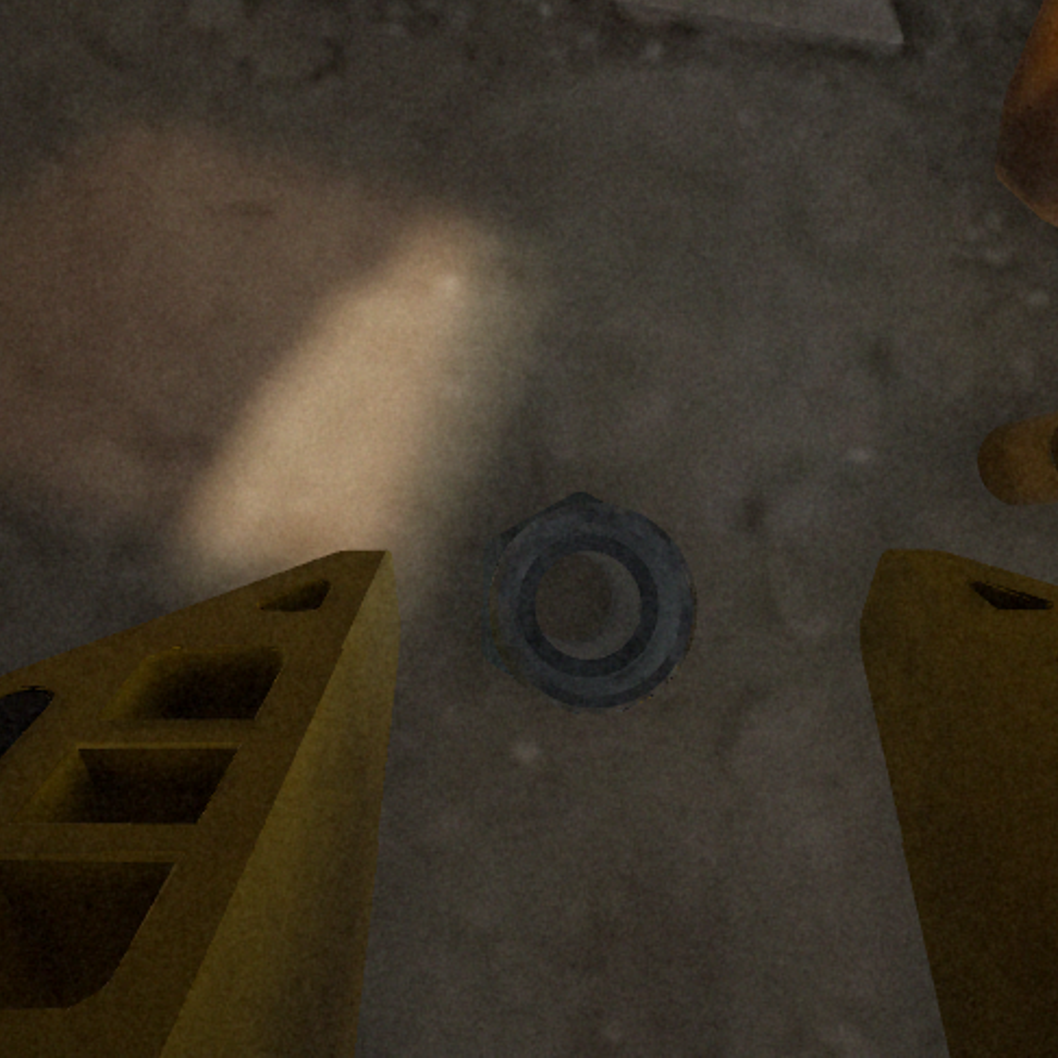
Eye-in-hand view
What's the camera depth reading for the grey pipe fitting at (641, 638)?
Approx. 0.106 metres
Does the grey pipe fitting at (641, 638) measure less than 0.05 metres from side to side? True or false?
True
